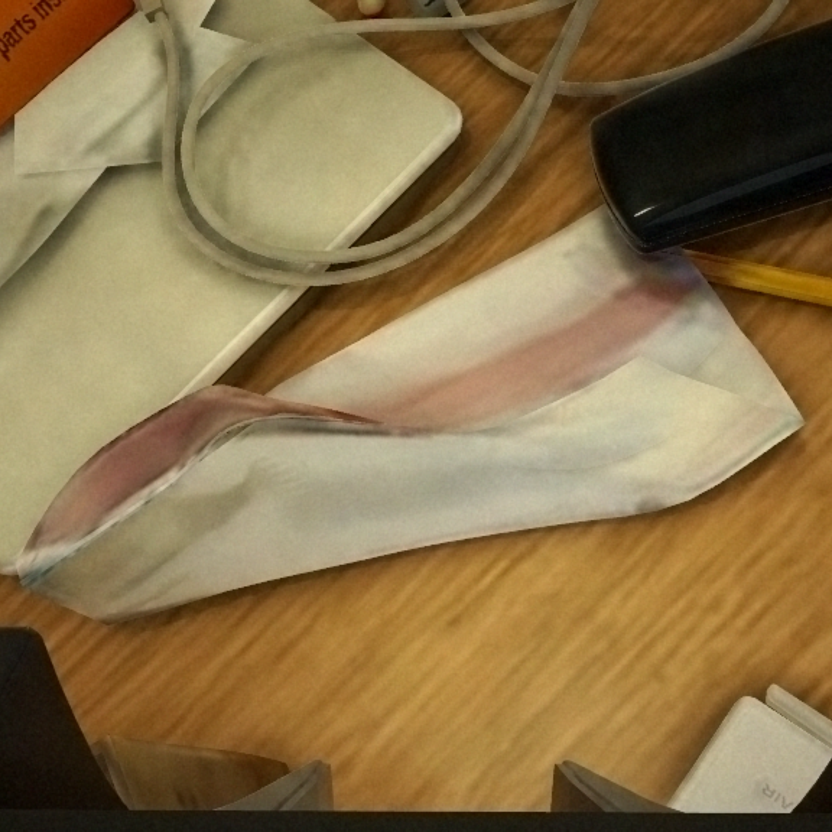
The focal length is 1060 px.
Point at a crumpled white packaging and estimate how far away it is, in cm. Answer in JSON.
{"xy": [569, 383], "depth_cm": 32.7}
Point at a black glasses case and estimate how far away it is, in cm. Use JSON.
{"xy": [821, 113], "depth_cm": 30.9}
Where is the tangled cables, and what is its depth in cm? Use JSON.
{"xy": [549, 72], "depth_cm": 33.3}
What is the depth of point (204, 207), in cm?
34.1
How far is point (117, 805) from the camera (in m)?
0.063
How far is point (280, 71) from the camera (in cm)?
38.6
